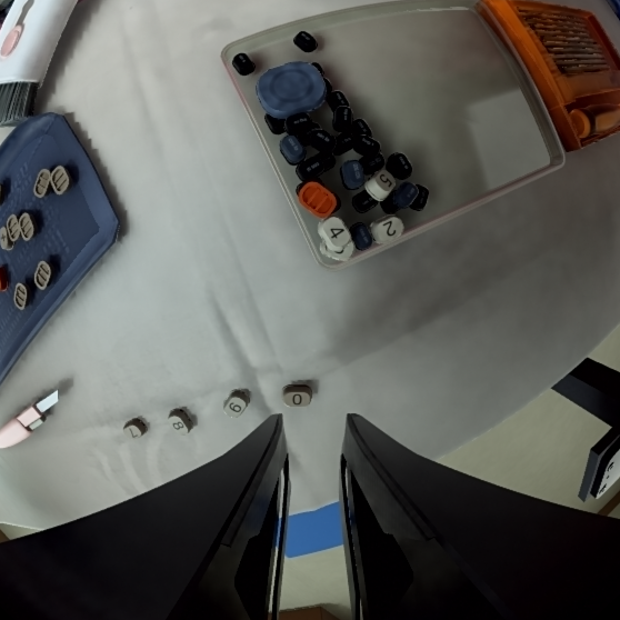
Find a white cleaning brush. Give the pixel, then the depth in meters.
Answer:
[9,100], 0.060 meters

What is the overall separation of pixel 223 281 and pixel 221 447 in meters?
0.07

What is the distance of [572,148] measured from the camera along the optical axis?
0.304 feet

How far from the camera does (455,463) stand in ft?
2.76

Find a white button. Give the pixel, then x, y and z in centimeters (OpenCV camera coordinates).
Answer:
(337,229), at (0.8, -2.4, 9.0)

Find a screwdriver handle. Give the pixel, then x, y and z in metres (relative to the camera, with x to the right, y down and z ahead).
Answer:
(610, 120), at (0.159, -0.092, 0.080)

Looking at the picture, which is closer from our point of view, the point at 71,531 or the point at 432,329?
the point at 71,531

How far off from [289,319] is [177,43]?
118 mm

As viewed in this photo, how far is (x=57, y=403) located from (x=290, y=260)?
0.13 metres

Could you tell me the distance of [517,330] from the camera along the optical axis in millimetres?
117

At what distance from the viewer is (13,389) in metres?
0.11

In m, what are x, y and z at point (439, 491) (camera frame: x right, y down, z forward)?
(0.018, 0.026, 0.035)

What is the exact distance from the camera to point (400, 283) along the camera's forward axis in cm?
10.7

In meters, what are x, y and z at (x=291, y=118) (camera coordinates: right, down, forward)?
(-0.005, -0.059, 0.081)

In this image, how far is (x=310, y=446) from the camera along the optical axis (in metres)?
0.12

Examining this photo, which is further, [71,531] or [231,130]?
[231,130]

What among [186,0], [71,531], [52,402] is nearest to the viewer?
[71,531]

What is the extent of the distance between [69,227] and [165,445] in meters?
0.10

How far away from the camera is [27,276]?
0.09 m

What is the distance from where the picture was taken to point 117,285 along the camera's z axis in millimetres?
99
